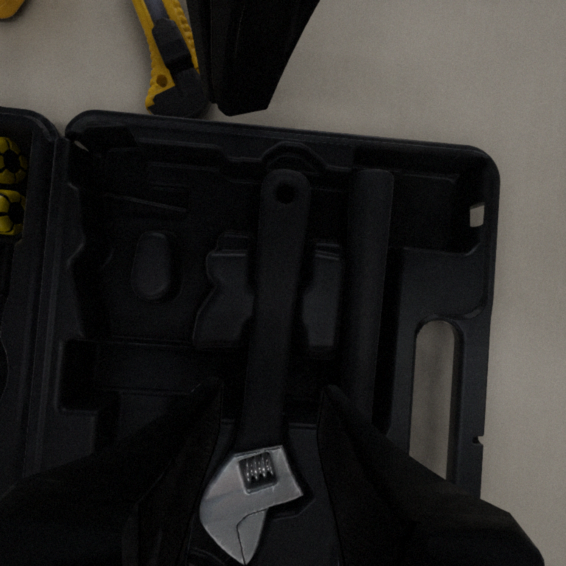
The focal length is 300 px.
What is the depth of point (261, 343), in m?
0.15
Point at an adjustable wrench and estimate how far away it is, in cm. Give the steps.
Location: (232, 502)
Opposite edges: (239, 562), (310, 193)
Apparent size = sqrt((310 - 239)**2 + (562 - 193)**2) = 376 px
True size ~ 18.2 cm
Depth = focal length * true size / apparent size = 300 * 18.2 / 376 = 14.5 cm
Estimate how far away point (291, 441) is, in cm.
14.7
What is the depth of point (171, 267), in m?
0.15
